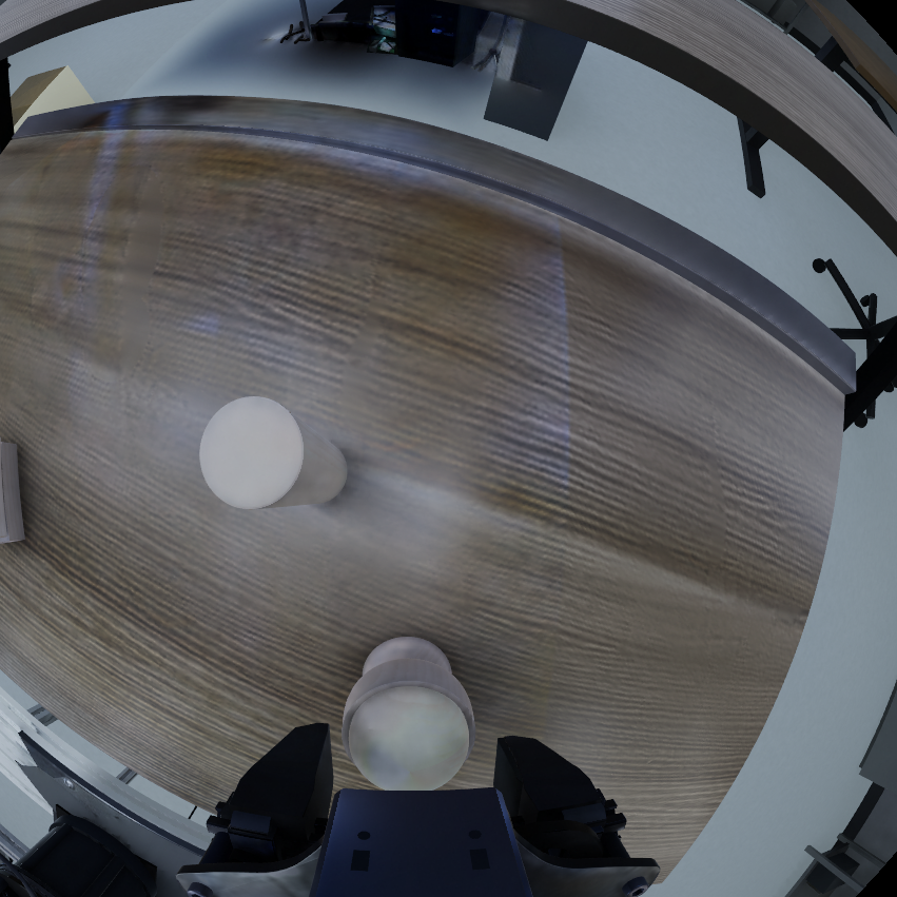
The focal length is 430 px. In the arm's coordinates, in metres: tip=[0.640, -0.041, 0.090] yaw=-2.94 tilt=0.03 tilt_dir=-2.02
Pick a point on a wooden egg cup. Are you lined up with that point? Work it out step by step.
Wooden egg cup: at (410, 664)
Spot straight below the gripper: (411, 706)
Error right in the picture ≈ 0.000 m
Error up in the picture ≈ 0.023 m
Picture right, in the arm's axes = (cos(yaw), sin(yaw)) = (cos(-2.94), sin(-2.94)) = (-0.980, -0.200)
Picture up, in the arm's axes = (-sin(yaw), cos(yaw)) = (0.200, -0.980)
Move = error right * picture right + error up * picture up = 0.000 * (-0.980, -0.200) + 0.023 * (0.200, -0.980) = (0.005, -0.023) m
New position = tip + move = (0.640, -0.041) + (0.005, -0.023) = (0.645, -0.064) m
Distance to move = sqrt(0.005^2 + (-0.023)^2) = 0.024 m
Lined up (within 0.02 m)? 0.024 >= 0.02, so no
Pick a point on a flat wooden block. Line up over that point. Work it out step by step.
Flat wooden block: at (6, 459)
Spot straight below the gripper: (411, 706)
Error right in the picture ≈ -0.247 m
Error up in the picture ≈ 0.099 m
Picture right, in the arm's axes = (cos(yaw), sin(yaw)) = (cos(-2.94), sin(-2.94)) = (-0.980, -0.200)
Picture up, in the arm's axes = (-sin(yaw), cos(yaw)) = (0.200, -0.980)
Move = error right * picture right + error up * picture up = -0.247 * (-0.980, -0.200) + 0.099 * (0.200, -0.980) = (0.262, -0.048) m
New position = tip + move = (0.640, -0.041) + (0.262, -0.048) = (0.902, -0.089) m
Distance to move = sqrt(0.262^2 + (-0.048)^2) = 0.266 m
Already lined up (within 0.02 m)? 0.266 >= 0.02, so no
